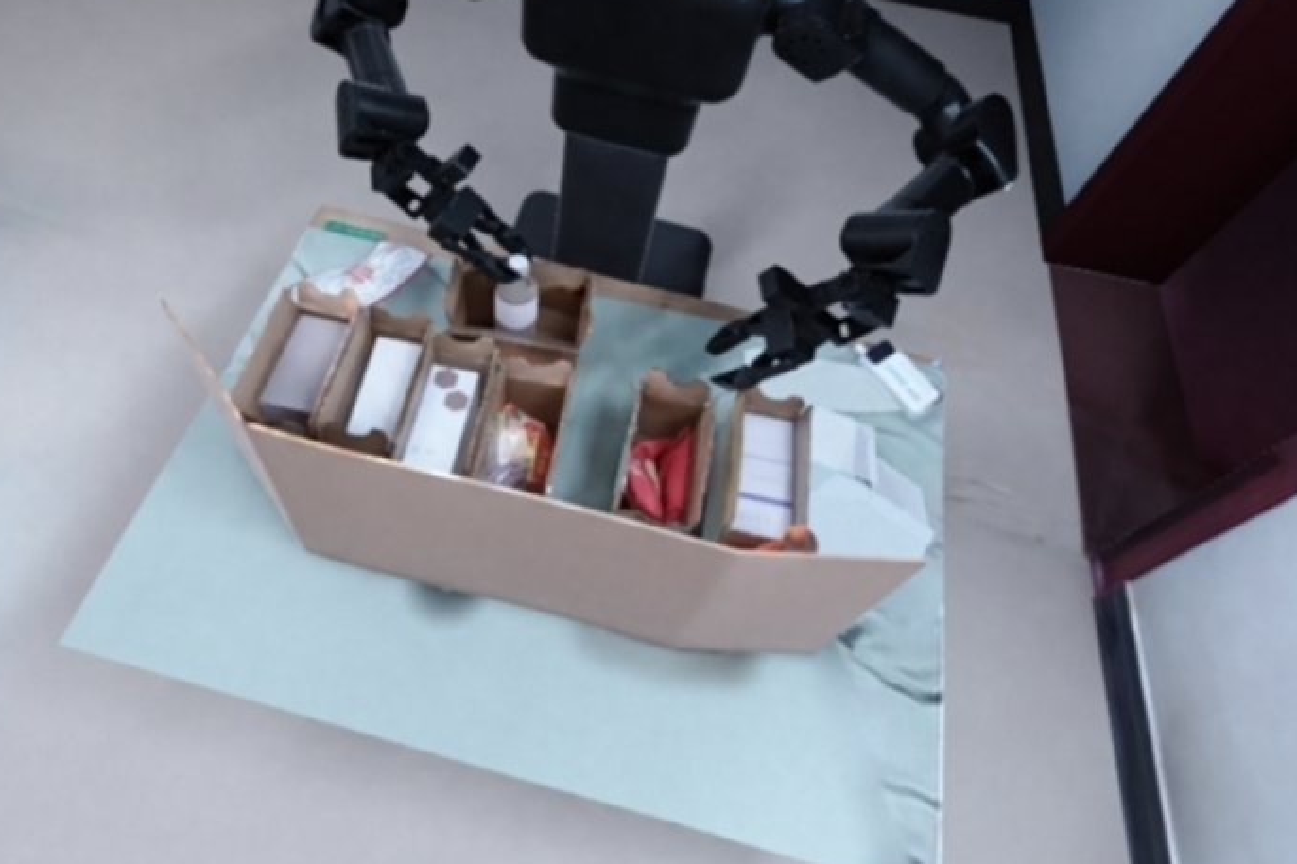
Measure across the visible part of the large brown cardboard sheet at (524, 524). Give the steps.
Real size ≈ 82.6 cm
Edges: (223, 420), (839, 633)
Apparent size = √((839 − 223)² + (633 − 420)²) = 652 px
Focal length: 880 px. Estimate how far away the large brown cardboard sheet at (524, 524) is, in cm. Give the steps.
Depth = focal length × real size ÷ apparent size = 880 × 82.6 ÷ 652 = 111.5 cm
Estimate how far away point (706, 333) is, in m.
1.604
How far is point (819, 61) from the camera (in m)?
1.181
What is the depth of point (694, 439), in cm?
137.6
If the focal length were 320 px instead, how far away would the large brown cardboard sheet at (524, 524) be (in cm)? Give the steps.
Depth = focal length × real size ÷ apparent size = 320 × 82.6 ÷ 652 = 40.5 cm
